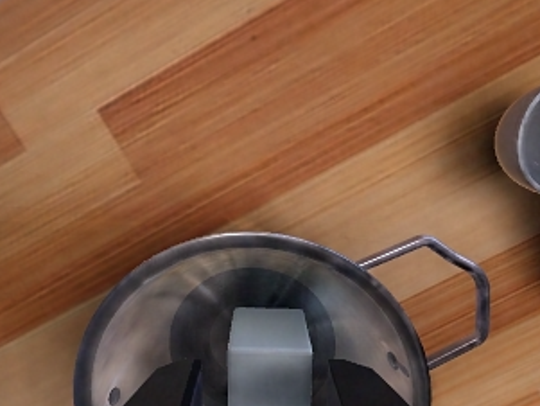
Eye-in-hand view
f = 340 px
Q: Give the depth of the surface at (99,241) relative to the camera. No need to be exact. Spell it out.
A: Thirteen centimetres
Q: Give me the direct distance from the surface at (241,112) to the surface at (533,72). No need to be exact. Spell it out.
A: Ten centimetres
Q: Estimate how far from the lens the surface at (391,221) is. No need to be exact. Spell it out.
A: Thirteen centimetres
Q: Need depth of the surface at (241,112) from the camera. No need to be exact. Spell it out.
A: Twelve centimetres
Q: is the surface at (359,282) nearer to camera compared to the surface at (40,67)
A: Yes
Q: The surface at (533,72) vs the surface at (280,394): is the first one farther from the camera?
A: Yes
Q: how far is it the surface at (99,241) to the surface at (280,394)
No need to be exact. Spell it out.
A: Eight centimetres
